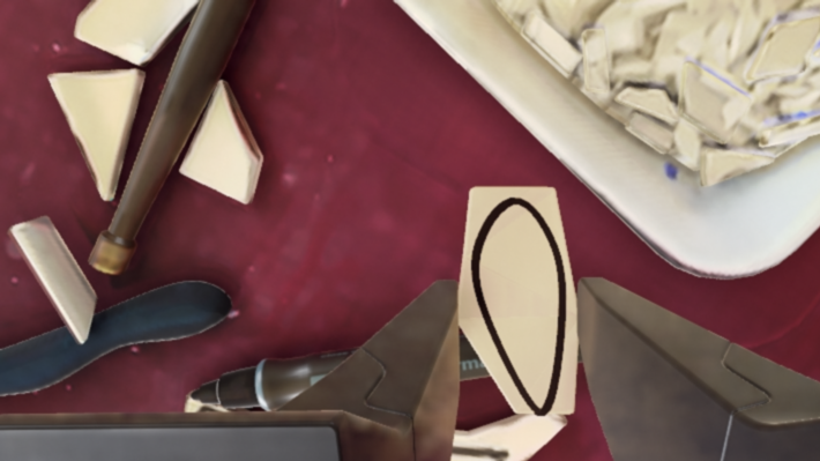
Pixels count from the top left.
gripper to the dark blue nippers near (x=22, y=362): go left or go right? left
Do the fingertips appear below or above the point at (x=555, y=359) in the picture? above
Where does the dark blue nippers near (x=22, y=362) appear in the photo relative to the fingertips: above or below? below
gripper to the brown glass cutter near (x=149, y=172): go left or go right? left
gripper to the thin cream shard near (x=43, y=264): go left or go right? left
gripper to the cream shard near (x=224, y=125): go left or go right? left
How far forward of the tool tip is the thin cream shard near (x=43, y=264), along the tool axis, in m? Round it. approx. 0.05 meters
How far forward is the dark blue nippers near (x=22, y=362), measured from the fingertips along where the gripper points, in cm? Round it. approx. 4 centimeters
